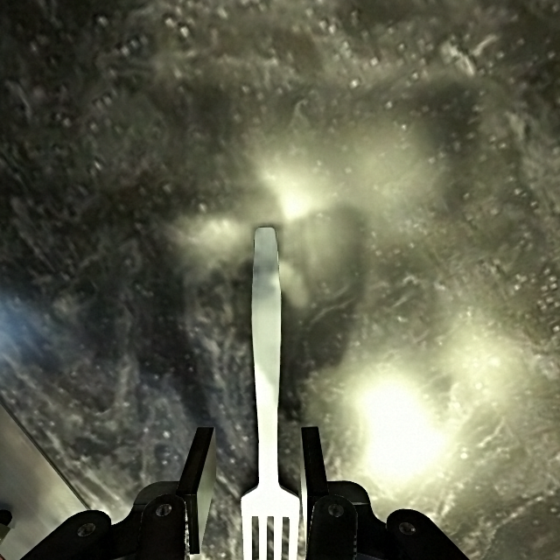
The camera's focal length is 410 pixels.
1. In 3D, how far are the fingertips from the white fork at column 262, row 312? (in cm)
5.1 centimeters
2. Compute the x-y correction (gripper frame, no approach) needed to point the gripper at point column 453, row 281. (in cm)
right by 7.4 centimeters / up by 6.2 centimeters
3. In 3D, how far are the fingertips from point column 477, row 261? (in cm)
10.8 centimeters
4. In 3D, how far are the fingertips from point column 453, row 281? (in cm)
9.7 centimeters
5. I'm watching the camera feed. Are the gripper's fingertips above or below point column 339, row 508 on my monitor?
above
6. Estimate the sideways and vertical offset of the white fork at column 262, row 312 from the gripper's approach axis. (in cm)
right by 0.1 centimeters / up by 5.0 centimeters
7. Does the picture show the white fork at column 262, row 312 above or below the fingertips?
above
